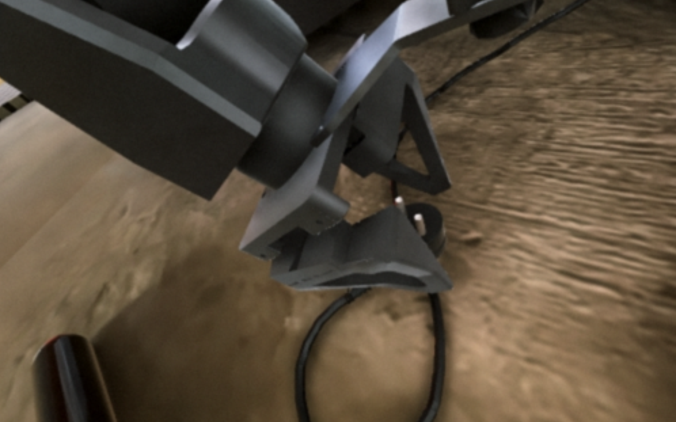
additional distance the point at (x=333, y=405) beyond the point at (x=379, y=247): 6.1cm
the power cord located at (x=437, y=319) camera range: 16.0cm
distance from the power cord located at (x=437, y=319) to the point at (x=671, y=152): 19.0cm
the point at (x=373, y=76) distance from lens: 8.7cm
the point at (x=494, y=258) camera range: 17.7cm
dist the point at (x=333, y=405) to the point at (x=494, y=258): 12.6cm
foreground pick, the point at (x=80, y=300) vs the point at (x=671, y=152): the point at (x=671, y=152)
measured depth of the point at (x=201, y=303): 22.1cm
